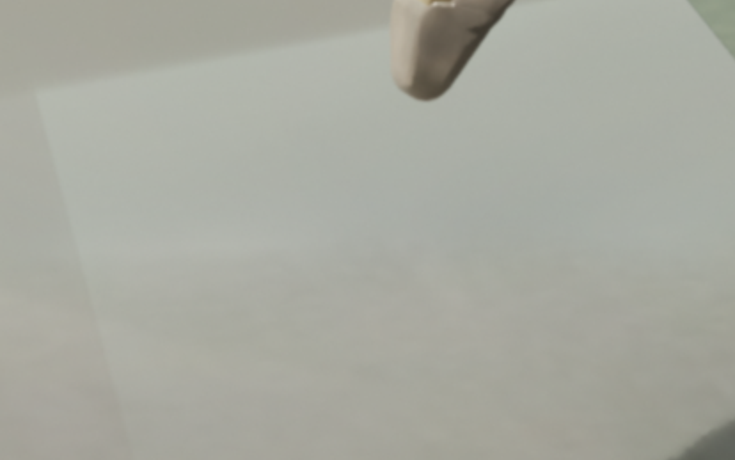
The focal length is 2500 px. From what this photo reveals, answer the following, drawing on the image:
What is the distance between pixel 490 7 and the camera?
1.742 feet

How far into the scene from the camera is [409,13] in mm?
541

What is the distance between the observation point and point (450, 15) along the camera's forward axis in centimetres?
53.1

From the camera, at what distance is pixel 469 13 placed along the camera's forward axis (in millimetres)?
531

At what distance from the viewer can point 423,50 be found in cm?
53.4

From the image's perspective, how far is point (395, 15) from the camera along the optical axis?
1.816 feet

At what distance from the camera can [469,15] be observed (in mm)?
531

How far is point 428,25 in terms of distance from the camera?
53.2 centimetres
